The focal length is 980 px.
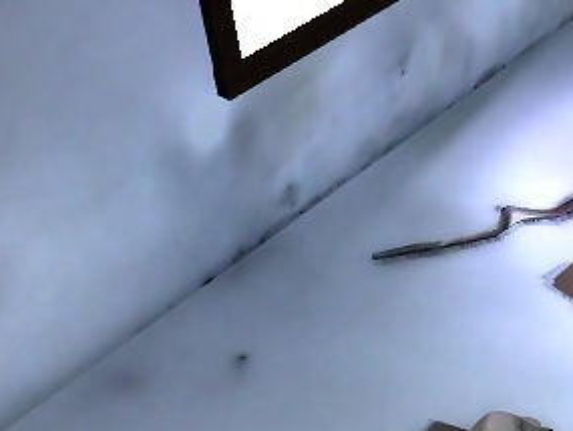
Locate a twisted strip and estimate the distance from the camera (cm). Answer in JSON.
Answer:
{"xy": [495, 228], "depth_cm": 149.2}

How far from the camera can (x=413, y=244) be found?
4.870 ft

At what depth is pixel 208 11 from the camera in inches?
50.74

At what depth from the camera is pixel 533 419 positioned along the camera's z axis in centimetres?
115.8

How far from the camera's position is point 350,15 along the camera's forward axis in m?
1.468
